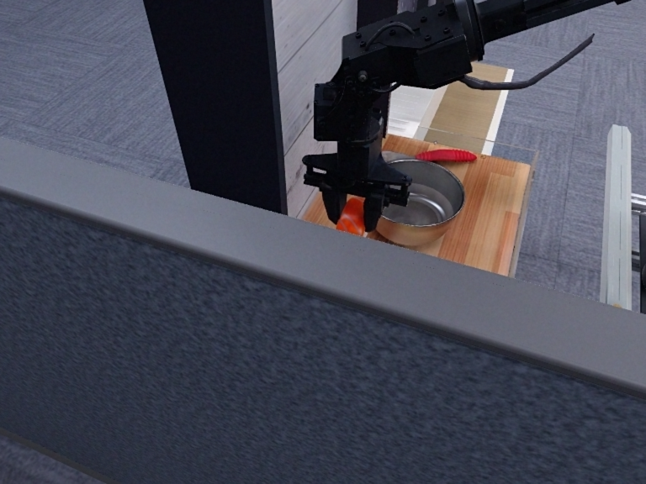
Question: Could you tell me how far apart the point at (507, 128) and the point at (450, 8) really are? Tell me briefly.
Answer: Around 155.0 centimetres, point to point.

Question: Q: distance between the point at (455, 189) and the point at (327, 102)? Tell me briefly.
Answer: 27.1 centimetres

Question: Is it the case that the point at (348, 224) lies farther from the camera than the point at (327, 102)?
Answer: yes

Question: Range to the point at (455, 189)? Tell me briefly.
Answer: 61.7 centimetres, roughly.

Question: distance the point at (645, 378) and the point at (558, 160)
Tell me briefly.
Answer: Straight line: 158.8 centimetres.

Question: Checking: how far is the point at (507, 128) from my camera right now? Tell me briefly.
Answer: Maybe 178.6 centimetres.

